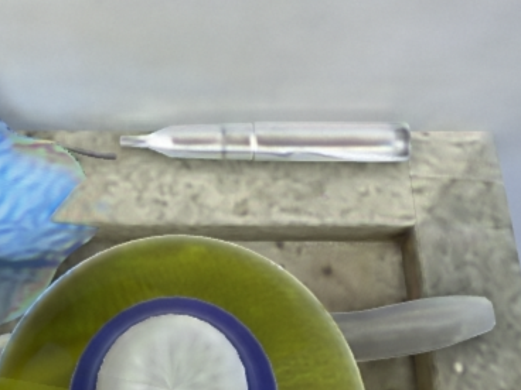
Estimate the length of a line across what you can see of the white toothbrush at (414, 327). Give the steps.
Actual span ≈ 1.8 cm
Edge pixels: (410, 301), (418, 353)
Apparent span = sqrt((418 - 410)^2 + (353 - 301)^2) = 53 px
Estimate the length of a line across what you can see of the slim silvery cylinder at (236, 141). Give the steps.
Actual span ≈ 11.1 cm
Edge pixels: (120, 141), (410, 141)
Apparent span = 410 - 120 = 290 px
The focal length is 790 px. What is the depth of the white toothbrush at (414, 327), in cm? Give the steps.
Depth = focal length * actual span / apparent span = 790 * 1.8 / 53 = 26.8 cm
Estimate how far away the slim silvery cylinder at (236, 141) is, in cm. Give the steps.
Depth = focal length * actual span / apparent span = 790 * 11.1 / 290 = 30.2 cm
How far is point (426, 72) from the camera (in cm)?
27.7
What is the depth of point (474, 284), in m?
0.291
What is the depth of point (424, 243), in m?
0.298
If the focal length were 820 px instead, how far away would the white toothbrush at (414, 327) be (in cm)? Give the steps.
Depth = focal length * actual span / apparent span = 820 * 1.8 / 53 = 27.8 cm
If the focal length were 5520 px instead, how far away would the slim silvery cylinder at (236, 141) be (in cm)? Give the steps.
Depth = focal length * actual span / apparent span = 5520 * 11.1 / 290 = 211.3 cm
